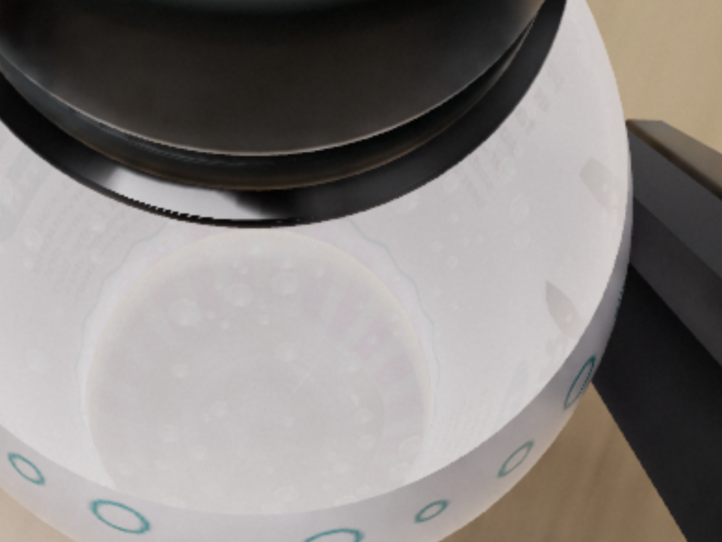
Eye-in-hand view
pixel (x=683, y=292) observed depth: 8.7cm
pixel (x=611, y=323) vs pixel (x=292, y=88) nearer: pixel (x=292, y=88)
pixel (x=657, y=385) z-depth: 9.4cm
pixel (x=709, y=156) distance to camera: 10.9cm
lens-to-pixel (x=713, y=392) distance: 8.7cm
